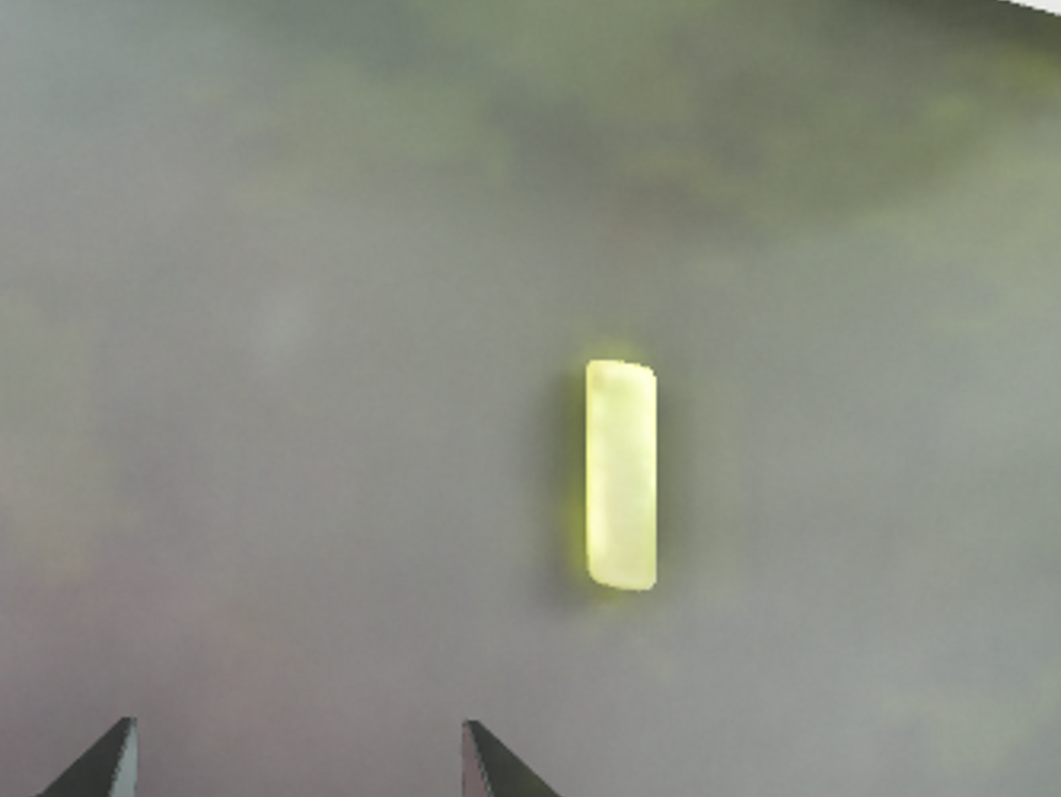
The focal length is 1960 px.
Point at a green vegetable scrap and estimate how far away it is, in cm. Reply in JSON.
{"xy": [632, 502], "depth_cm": 25.2}
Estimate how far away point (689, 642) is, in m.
0.27
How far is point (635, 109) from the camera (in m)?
0.25
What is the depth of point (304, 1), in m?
0.24
